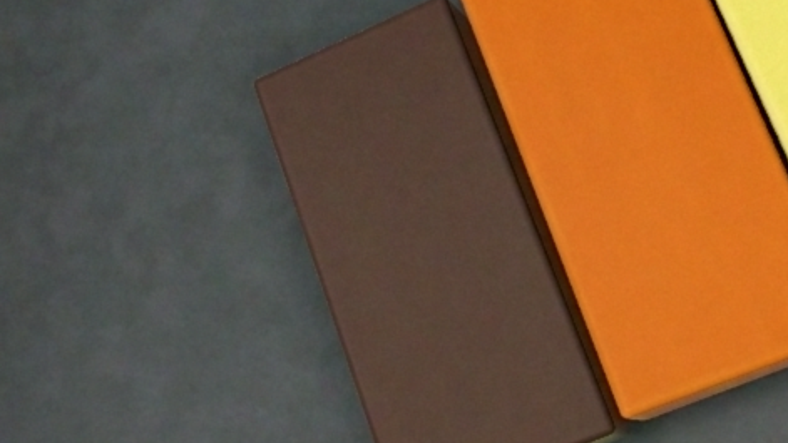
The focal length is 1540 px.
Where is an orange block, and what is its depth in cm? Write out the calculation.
Location: (636, 188)
Edges: (543, 215), (761, 118)
Apparent size = sqrt((761 - 543)^2 + (215 - 118)^2) = 239 px
True size ≈ 2.8 cm
Depth = focal length * true size / apparent size = 1540 * 2.8 / 239 = 18.0 cm
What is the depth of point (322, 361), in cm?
20.6
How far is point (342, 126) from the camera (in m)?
0.198
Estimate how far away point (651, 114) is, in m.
0.185
